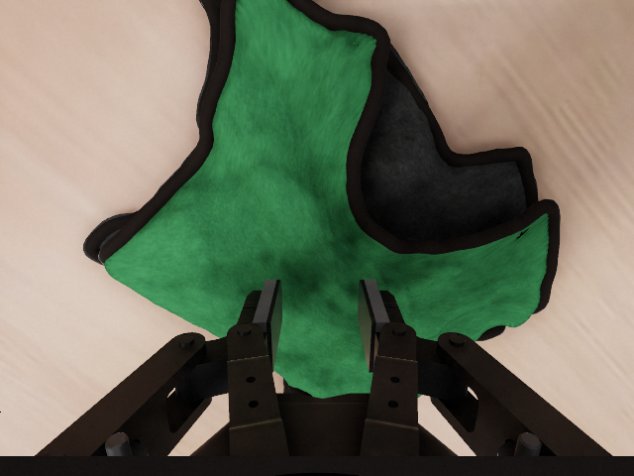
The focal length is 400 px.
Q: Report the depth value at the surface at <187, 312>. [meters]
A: 0.205 m
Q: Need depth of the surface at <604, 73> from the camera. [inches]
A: 7.3 in
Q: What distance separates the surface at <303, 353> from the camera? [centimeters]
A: 22.5 cm
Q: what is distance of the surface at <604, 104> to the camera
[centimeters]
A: 19.2 cm
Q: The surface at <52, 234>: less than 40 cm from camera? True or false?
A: True
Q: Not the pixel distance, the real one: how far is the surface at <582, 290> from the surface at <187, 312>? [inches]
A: 8.6 in
